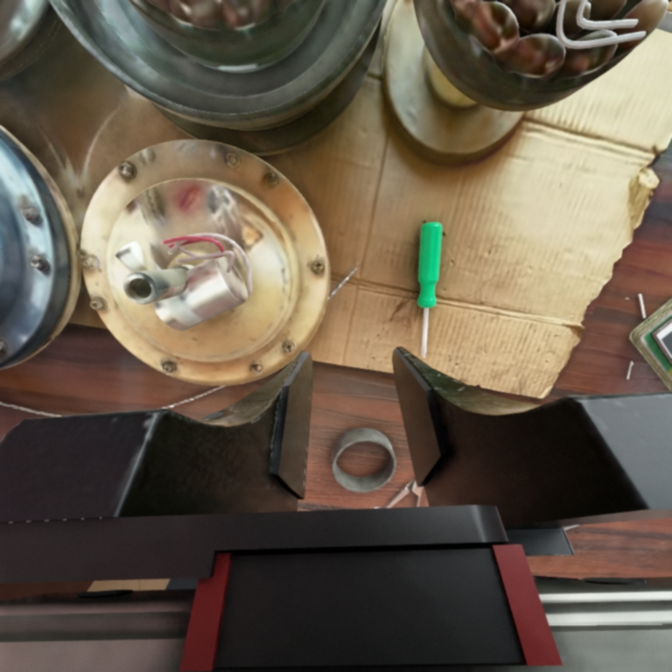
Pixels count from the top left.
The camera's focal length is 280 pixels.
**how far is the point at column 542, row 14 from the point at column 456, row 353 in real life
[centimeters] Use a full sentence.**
The Euclidean distance from the point at column 456, row 353 to the point at column 542, row 14 measures 23 centimeters.

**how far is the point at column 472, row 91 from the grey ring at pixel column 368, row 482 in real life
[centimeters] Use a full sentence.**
The Euclidean distance from the grey ring at pixel column 368, row 482 to the point at column 472, row 91 measures 35 centimeters.

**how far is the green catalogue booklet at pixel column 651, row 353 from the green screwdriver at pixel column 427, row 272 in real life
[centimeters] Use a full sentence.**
The Euclidean distance from the green screwdriver at pixel column 427, row 272 to the green catalogue booklet at pixel column 651, row 353 measures 27 centimeters.

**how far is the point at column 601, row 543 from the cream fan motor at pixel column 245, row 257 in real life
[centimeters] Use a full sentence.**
The Euclidean distance from the cream fan motor at pixel column 245, row 257 to the point at column 601, row 543 measures 58 centimeters.

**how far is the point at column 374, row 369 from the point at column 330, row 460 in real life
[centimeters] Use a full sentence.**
The Euclidean distance from the point at column 330, row 460 to the point at column 374, row 369 measures 12 centimeters.

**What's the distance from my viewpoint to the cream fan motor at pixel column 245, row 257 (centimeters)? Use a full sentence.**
The range from the camera to the cream fan motor at pixel column 245, row 257 is 15 centimeters.

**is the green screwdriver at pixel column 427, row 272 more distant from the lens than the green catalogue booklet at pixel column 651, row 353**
no

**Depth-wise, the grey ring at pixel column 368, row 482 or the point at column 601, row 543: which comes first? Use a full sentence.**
Between the grey ring at pixel column 368, row 482 and the point at column 601, row 543, the one more in the foreground is the grey ring at pixel column 368, row 482.

